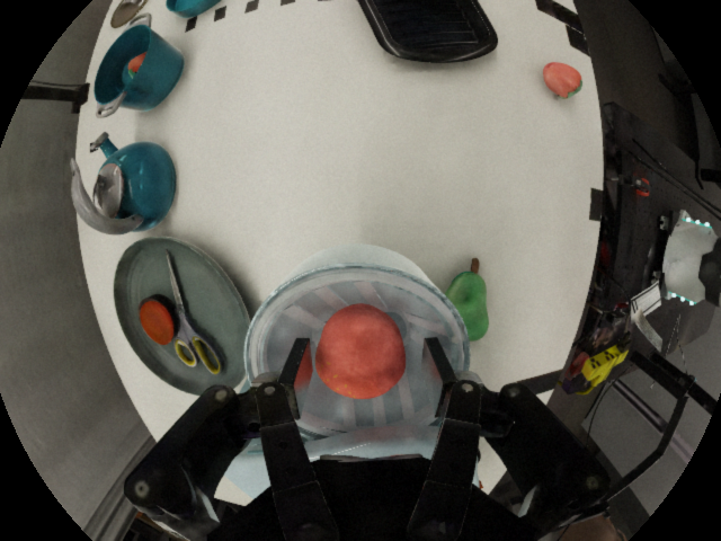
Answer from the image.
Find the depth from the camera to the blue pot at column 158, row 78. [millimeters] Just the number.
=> 191
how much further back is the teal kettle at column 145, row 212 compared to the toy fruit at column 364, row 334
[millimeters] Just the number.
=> 125
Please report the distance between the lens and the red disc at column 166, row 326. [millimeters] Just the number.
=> 297
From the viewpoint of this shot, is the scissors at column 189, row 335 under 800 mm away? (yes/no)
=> yes
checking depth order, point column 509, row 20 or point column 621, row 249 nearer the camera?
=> point column 509, row 20
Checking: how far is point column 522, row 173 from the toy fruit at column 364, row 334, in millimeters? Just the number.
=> 298
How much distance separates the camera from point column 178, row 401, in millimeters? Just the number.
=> 377
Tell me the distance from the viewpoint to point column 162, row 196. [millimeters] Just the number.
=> 253
